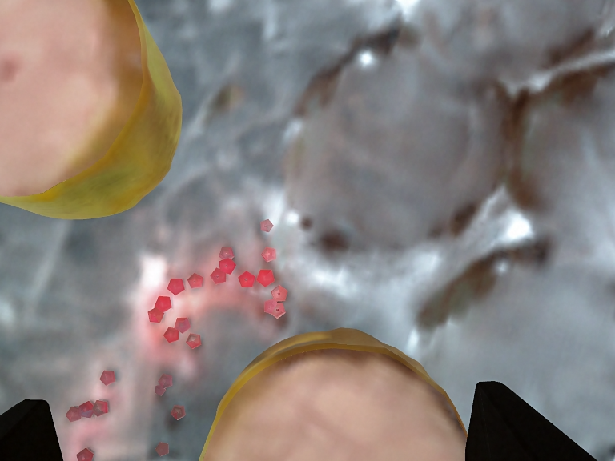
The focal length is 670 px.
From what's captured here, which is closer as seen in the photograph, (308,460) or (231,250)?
(308,460)

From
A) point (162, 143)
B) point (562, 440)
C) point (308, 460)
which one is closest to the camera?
point (562, 440)

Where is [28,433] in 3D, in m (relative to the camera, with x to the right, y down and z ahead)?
(-0.032, 0.024, 0.078)

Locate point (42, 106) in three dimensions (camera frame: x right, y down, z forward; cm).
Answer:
(-3.6, -1.7, 9.2)

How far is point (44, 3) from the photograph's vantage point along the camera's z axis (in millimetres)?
93

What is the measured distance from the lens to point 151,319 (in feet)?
0.392

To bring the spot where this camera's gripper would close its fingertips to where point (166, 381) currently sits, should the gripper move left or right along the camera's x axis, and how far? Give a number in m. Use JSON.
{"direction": "left", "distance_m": 0.019}

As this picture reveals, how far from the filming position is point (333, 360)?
0.293 feet

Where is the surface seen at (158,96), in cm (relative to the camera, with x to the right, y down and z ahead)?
(-2.2, -2.0, 9.8)

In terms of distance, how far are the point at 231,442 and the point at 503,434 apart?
0.036 m

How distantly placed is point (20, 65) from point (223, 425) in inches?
2.23

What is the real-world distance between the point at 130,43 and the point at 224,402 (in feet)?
0.167

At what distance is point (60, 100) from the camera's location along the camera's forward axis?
92mm

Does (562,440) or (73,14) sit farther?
(73,14)

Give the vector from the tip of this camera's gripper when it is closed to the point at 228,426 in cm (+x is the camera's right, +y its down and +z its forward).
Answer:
(-0.5, 0.1, 0.2)

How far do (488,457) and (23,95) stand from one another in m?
0.076

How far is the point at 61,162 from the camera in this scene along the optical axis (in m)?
0.091

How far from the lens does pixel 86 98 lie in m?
0.092

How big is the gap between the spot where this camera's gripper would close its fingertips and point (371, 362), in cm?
1.7

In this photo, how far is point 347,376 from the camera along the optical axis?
0.291ft

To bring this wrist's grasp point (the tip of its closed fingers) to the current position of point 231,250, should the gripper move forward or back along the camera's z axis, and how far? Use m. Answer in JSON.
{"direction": "forward", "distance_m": 0.034}

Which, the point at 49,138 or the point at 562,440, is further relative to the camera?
the point at 49,138

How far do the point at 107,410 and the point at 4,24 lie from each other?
6.6 centimetres

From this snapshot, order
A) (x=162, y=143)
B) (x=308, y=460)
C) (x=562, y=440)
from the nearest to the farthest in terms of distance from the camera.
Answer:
(x=562, y=440)
(x=308, y=460)
(x=162, y=143)

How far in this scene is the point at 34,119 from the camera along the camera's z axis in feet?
0.301

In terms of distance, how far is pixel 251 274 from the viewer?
121mm
